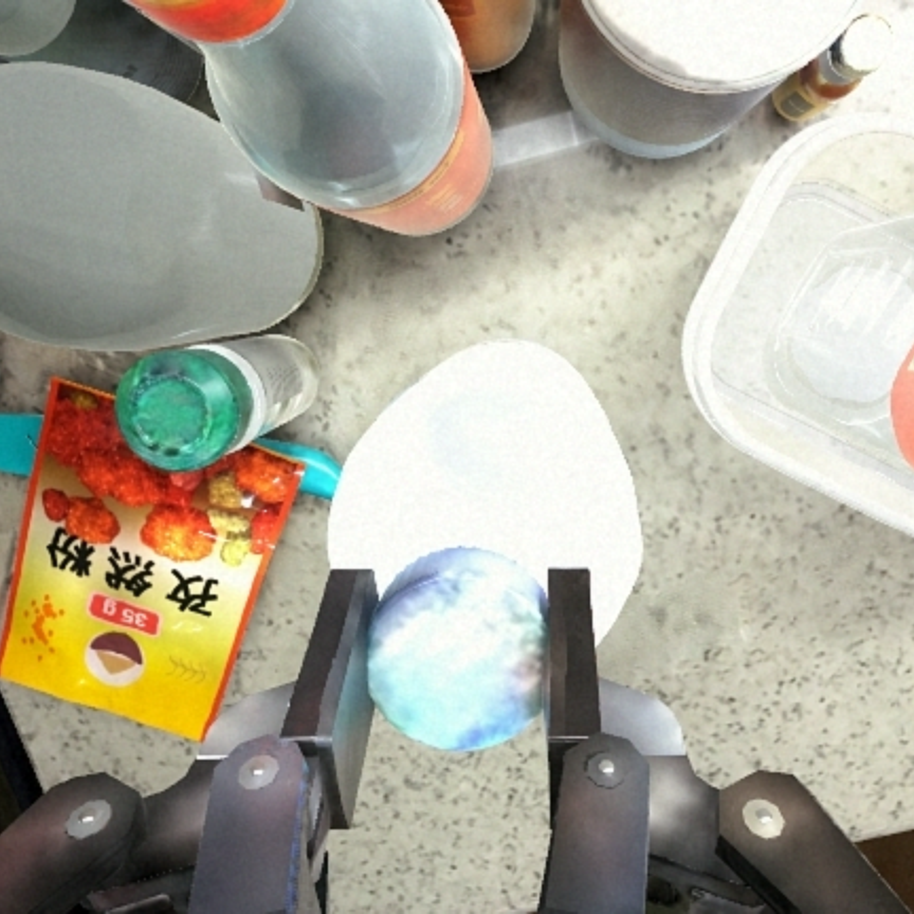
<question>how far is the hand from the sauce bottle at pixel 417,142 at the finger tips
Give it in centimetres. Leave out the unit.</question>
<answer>12.7</answer>
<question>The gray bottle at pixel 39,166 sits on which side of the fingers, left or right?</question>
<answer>left</answer>
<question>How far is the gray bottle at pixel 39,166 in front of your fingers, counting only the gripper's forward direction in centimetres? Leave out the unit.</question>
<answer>8.7</answer>
